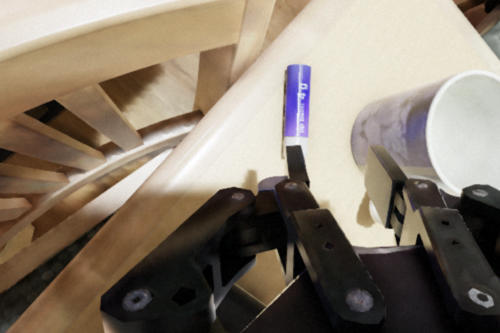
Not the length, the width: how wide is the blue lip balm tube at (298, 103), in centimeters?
1.8 cm
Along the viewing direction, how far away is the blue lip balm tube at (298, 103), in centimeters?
26.5 cm
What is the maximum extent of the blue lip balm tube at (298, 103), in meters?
0.046 m
